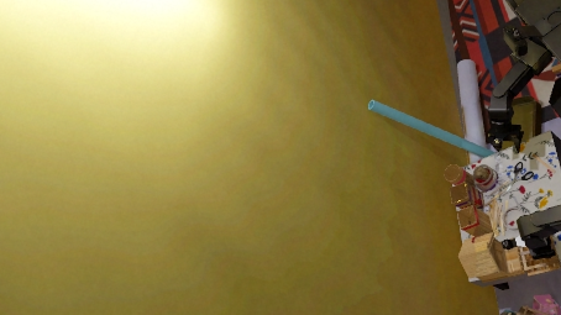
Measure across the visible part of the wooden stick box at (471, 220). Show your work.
Physical size ≈ 11.8 cm
Edges: (459, 224), (489, 216)
Size in the image = √((489 - 459)² + (224 - 216)²) = 31 px
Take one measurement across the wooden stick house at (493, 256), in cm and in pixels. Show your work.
Physical size ≈ 19.9 cm
Edges: (462, 265), (520, 249)
Size in the image = √((520 - 462)² + (265 - 249)²) = 60 px
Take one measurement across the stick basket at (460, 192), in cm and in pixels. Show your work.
Physical size ≈ 12.1 cm
Edges: (451, 195), (483, 195)
Size in the image = 483 - 451 = 32 px
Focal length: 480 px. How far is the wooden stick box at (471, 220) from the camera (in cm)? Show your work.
Distance from the camera = focal length × physical size / size in the image = 480 × 11.8 / 31 = 182.7 cm
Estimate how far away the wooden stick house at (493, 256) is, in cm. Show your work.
Distance from the camera = focal length × physical size / size in the image = 480 × 19.9 / 60 = 159.2 cm
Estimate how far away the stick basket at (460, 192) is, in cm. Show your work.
Distance from the camera = focal length × physical size / size in the image = 480 × 12.1 / 32 = 181.5 cm
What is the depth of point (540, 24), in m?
1.255
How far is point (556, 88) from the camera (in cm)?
177.4
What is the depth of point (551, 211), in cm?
137.3
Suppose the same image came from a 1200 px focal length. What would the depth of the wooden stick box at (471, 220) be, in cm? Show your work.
Distance from the camera = focal length × physical size / size in the image = 1200 × 11.8 / 31 = 456.8 cm
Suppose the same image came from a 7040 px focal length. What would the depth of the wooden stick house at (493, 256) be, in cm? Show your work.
Distance from the camera = focal length × physical size / size in the image = 7040 × 19.9 / 60 = 2334.9 cm
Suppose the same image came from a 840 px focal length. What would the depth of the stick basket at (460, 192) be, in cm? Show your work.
Distance from the camera = focal length × physical size / size in the image = 840 × 12.1 / 32 = 317.6 cm
